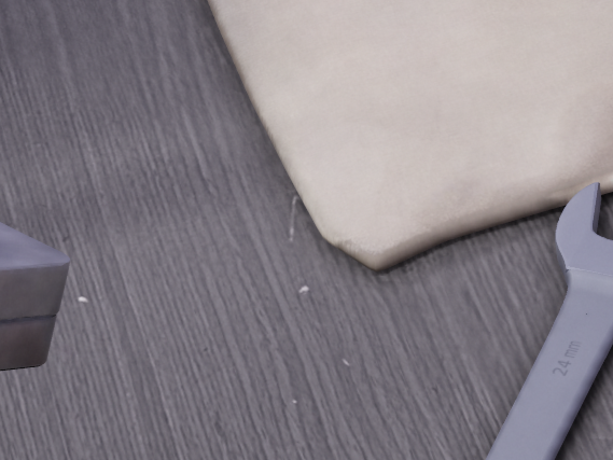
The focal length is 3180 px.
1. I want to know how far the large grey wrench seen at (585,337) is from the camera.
39.3 in.
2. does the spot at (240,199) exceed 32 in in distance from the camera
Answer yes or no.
Yes.
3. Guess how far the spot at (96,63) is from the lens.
44.8 in.
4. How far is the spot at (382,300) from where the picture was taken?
40.7 in.
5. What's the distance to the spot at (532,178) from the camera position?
41.4 in.
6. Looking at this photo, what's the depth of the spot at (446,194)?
41.4 in.
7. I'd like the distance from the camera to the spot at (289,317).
40.7 in.
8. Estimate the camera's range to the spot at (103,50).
45.0 in.
